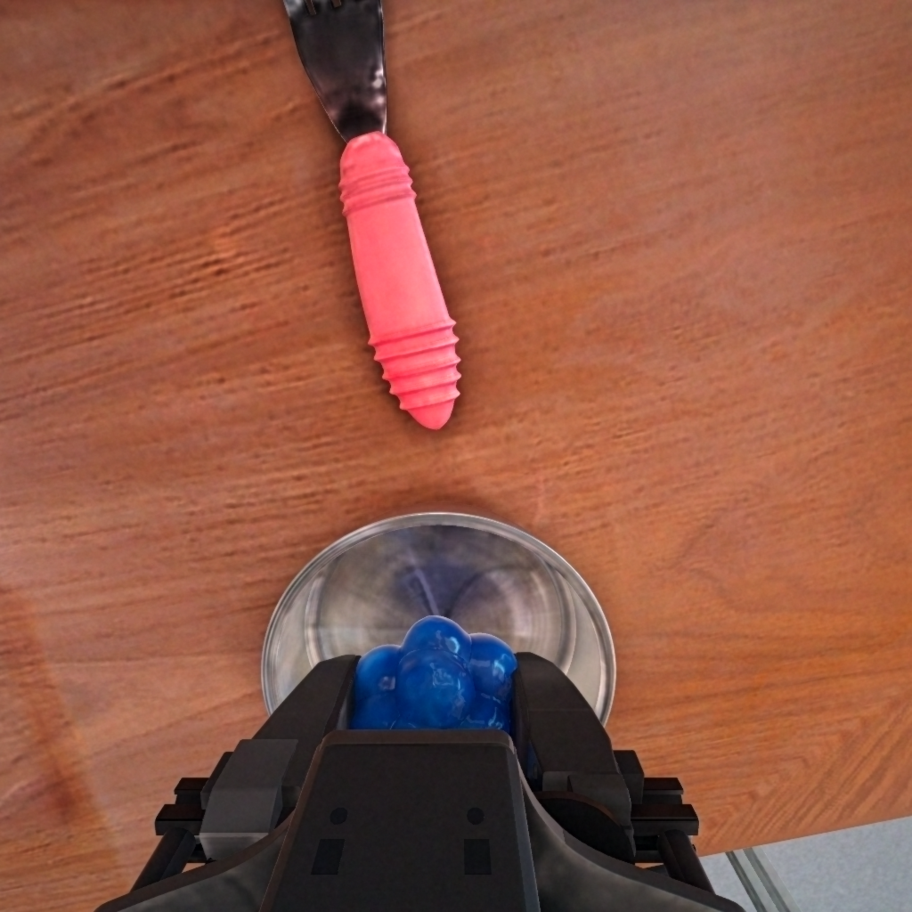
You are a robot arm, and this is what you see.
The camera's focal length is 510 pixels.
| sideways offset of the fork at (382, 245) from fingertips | 1.3cm left |
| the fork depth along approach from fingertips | 1.4cm |
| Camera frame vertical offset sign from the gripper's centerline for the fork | up |
